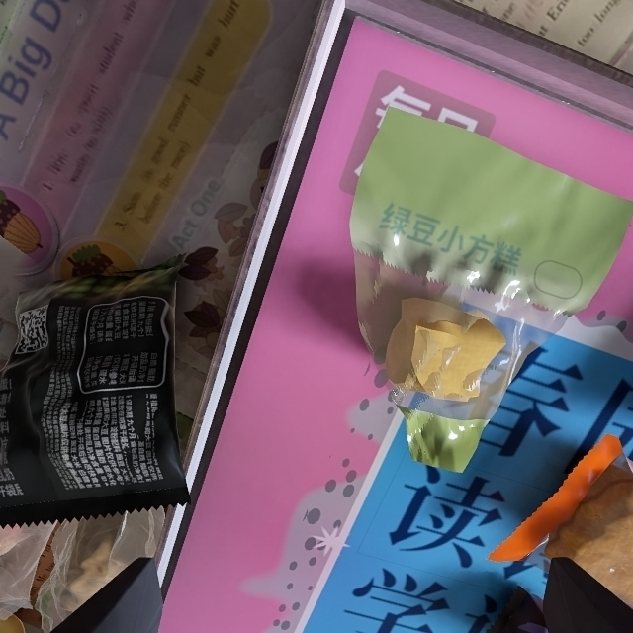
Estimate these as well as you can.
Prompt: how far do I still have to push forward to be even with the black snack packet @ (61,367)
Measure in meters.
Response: 0.053

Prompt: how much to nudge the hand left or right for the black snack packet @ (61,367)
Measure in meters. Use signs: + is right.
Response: -0.079

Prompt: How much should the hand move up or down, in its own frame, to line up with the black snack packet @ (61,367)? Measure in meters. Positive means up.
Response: 0.018

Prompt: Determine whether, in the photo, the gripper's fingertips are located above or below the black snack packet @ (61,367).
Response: below

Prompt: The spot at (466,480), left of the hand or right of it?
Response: right

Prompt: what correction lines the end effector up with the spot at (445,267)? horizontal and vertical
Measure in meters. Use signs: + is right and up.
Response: 0.026, 0.042

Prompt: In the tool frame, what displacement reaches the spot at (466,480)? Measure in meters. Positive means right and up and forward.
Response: 0.041, -0.038, 0.075

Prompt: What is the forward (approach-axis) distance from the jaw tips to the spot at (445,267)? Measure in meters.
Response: 0.067

